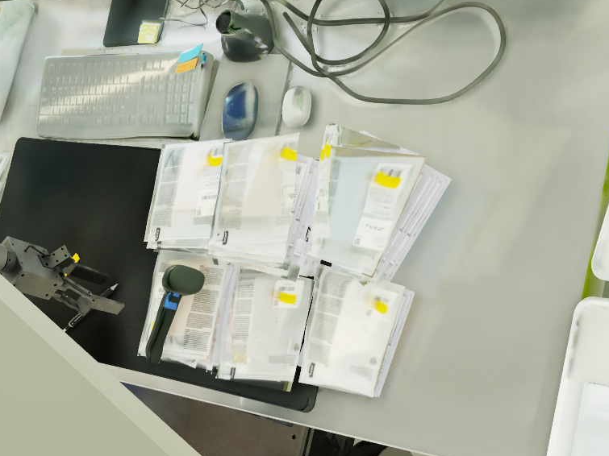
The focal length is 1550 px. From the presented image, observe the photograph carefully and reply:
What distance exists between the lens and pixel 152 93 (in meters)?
2.77

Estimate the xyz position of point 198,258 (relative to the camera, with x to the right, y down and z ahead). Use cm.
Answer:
(-17.4, 5.0, 255.3)

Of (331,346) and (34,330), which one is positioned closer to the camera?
(34,330)

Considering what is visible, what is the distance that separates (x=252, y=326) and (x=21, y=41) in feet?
3.11

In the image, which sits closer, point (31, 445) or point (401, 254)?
point (31, 445)

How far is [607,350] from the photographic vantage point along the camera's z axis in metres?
2.14

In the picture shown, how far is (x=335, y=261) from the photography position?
7.644 feet

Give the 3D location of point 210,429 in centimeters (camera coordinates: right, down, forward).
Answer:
(-20.0, 42.9, 331.4)

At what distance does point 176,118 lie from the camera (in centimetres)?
272.8

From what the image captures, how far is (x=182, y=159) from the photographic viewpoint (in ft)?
8.53

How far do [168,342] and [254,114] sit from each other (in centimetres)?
40.6

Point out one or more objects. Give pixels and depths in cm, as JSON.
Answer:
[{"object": "grey keyboard", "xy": [137, 79], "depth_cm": 280.3}, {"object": "blue mouse", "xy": [241, 109], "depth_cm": 261.1}]

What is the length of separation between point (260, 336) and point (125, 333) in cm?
34.4

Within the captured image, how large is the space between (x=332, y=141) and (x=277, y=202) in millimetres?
128

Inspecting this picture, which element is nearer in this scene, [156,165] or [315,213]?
[315,213]

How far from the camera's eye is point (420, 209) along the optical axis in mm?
2302

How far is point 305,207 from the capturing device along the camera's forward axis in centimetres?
240.4

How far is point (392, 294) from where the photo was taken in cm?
229.6
